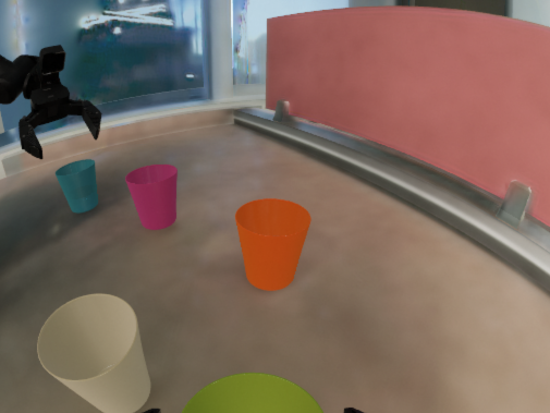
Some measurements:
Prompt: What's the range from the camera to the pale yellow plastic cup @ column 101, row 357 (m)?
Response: 0.207 m

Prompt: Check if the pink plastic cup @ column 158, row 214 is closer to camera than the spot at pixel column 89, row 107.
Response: yes

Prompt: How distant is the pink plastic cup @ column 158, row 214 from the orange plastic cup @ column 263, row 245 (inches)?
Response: 8.1 in

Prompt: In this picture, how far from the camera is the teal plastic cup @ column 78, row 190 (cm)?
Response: 44.1 cm

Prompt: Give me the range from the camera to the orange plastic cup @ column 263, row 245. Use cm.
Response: 28.4 cm

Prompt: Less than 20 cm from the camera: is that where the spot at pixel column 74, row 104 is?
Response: no

